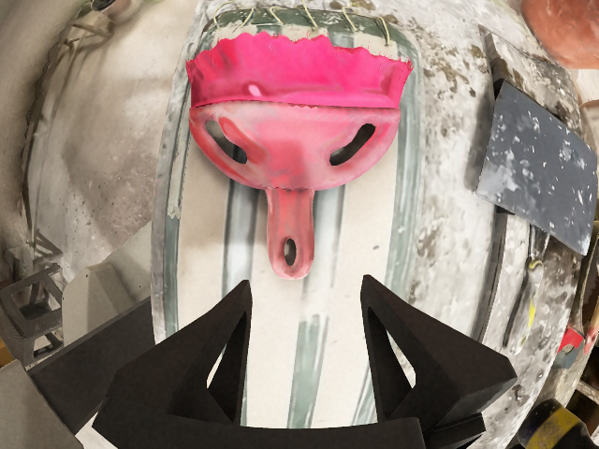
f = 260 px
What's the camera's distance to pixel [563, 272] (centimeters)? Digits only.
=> 19.0
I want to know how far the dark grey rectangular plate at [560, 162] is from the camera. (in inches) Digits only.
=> 7.2
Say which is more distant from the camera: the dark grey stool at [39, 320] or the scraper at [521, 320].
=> dark grey stool
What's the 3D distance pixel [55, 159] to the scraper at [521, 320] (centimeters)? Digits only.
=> 175.7
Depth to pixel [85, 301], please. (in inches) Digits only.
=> 20.7
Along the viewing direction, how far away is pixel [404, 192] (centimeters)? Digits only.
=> 19.7
